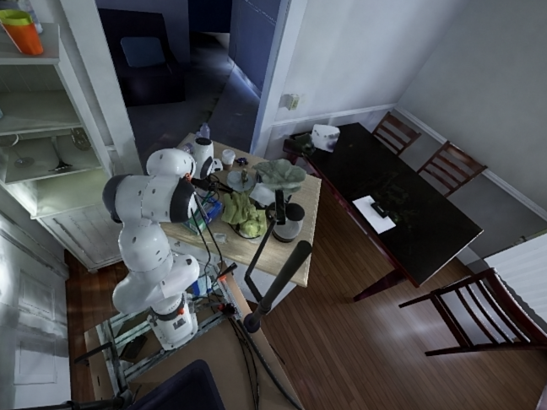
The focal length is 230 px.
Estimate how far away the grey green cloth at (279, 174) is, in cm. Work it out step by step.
Actual span ≈ 29.6 cm
Opposite edges: (258, 162), (301, 188)
Span in pixels = √((301 − 258)² + (188 − 162)²) = 50 px
Depth = focal length × actual span ÷ span in pixels = 230 × 29.6 ÷ 50 = 136.2 cm
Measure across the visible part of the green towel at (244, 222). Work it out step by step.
Actual span ≈ 30.6 cm
Opposite edges: (237, 193), (250, 242)
Span in pixels = √((250 − 237)² + (242 − 193)²) = 51 px
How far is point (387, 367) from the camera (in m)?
1.76
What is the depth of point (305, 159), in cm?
209.6
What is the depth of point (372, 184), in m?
1.95
